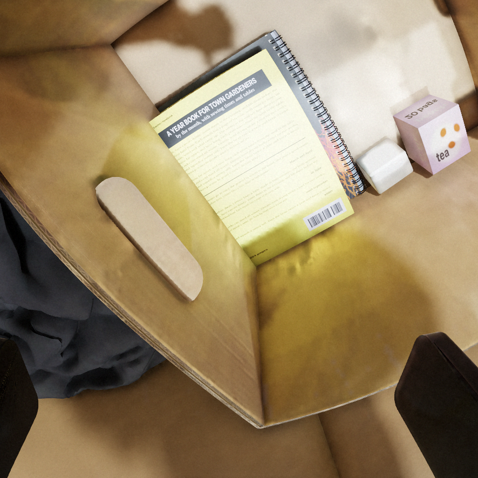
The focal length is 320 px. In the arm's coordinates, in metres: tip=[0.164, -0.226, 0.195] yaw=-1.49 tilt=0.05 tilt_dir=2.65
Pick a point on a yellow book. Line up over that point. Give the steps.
Yellow book: at (225, 157)
Spot straight below the gripper: (213, 164)
Gap right in the picture: about 0.013 m
Gap up in the picture: about 0.007 m
Picture right, in the arm's axes = (cos(yaw), sin(yaw)) = (cos(-1.49), sin(-1.49)) = (0.081, -0.997)
Picture up, in the arm's axes = (-sin(yaw), cos(yaw)) = (0.997, 0.081)
Move = gap right * picture right + gap up * picture up = 0.013 * (0.081, -0.997) + 0.007 * (0.997, 0.081) = (0.008, -0.012) m
New position = tip + move = (0.164, -0.226) + (0.008, -0.012) = (0.172, -0.238) m
Distance to move = sqrt(0.008^2 + (-0.012)^2) = 0.014 m
Already lined up (within 0.02 m)? 0.014 < 0.02, so yes
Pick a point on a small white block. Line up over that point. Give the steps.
Small white block: at (386, 163)
Spot straight below the gripper: (213, 164)
Gap right in the picture: about 0.191 m
Gap up in the picture: about 0.011 m
Picture right, in the arm's axes = (cos(yaw), sin(yaw)) = (cos(-1.49), sin(-1.49)) = (0.081, -0.997)
Picture up, in the arm's axes = (-sin(yaw), cos(yaw)) = (0.997, 0.081)
Move = gap right * picture right + gap up * picture up = 0.191 * (0.081, -0.997) + 0.011 * (0.997, 0.081) = (0.026, -0.190) m
New position = tip + move = (0.164, -0.226) + (0.026, -0.190) = (0.190, -0.416) m
Distance to move = sqrt(0.026^2 + (-0.190)^2) = 0.192 m
Already lined up (within 0.02 m)? 0.192 >= 0.02, so no
